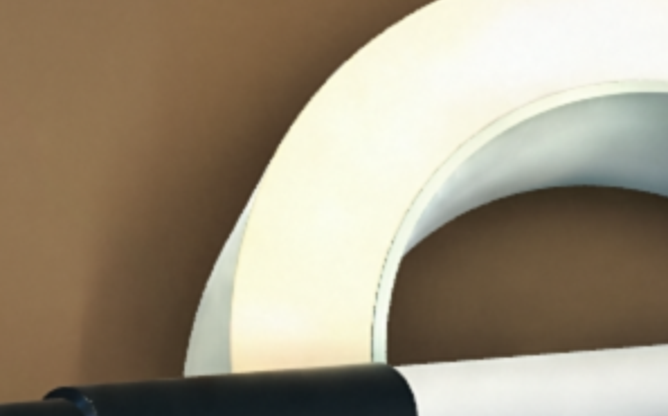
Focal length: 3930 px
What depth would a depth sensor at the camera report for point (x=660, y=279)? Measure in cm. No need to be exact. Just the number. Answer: 49
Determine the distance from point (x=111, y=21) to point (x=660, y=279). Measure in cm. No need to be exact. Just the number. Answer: 7
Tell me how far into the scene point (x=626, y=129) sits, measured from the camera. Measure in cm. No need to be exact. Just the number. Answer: 48
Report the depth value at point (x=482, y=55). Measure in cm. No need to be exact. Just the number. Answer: 46
